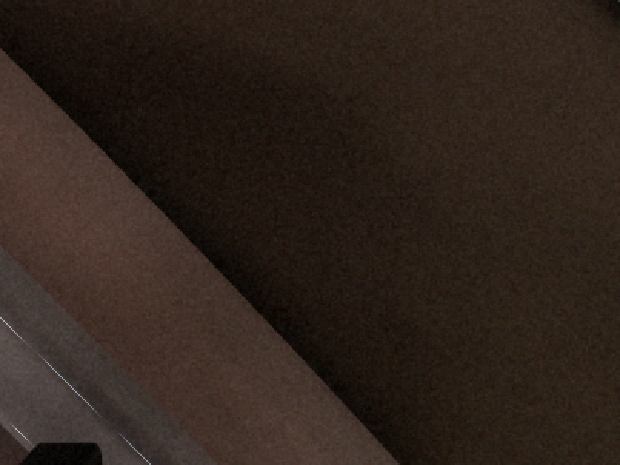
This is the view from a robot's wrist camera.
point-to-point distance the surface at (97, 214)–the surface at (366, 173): 7 cm
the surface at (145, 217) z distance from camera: 27 cm
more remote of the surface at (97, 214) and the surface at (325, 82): The surface at (325, 82)
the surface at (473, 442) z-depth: 31 cm
